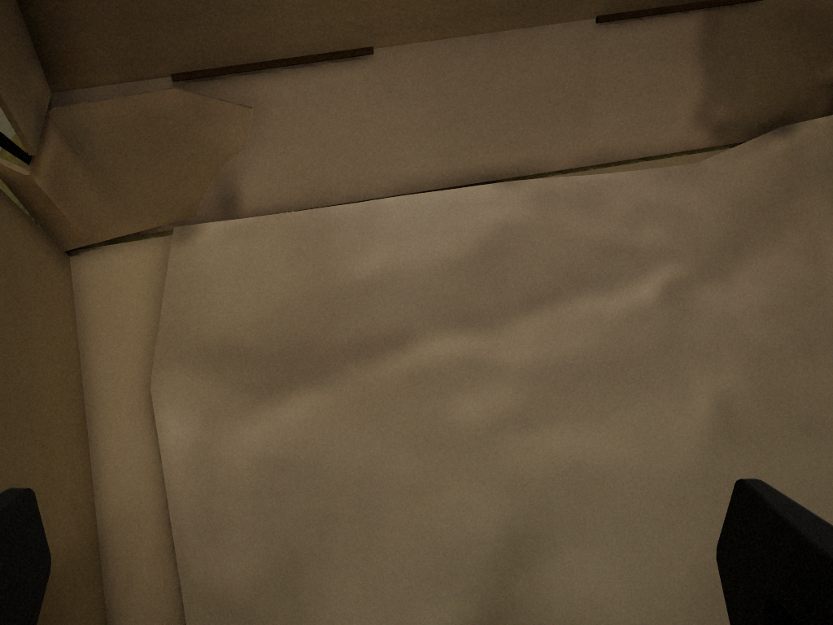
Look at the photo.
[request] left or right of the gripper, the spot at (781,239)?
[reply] Right
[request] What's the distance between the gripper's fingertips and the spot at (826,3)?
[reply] About 22 cm
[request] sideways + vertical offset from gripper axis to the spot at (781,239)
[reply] Right 11 cm, then down 3 cm
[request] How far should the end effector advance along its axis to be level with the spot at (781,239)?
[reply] About 14 cm
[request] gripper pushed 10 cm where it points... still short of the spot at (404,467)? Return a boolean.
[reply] False
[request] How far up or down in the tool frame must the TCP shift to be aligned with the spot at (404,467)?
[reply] Down 6 cm
